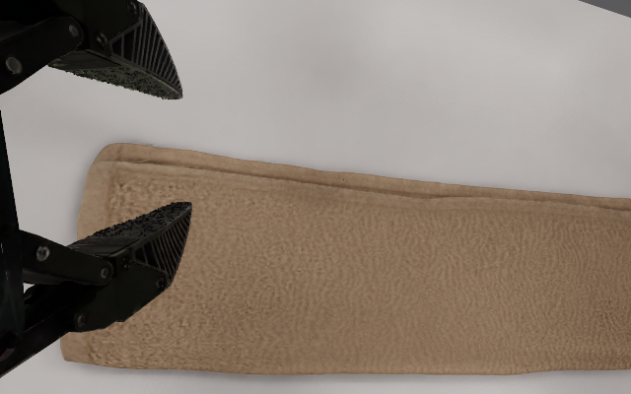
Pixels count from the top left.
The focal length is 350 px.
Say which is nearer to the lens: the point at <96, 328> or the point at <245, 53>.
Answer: point at <96, 328>
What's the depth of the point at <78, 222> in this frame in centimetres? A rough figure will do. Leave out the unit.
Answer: 26
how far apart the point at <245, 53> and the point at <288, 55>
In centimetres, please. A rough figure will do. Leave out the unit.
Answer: 4
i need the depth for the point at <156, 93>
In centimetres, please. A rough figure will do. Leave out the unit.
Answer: 17
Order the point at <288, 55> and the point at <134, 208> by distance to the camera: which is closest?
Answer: point at <134, 208>
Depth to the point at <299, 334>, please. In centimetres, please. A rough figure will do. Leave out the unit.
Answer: 28
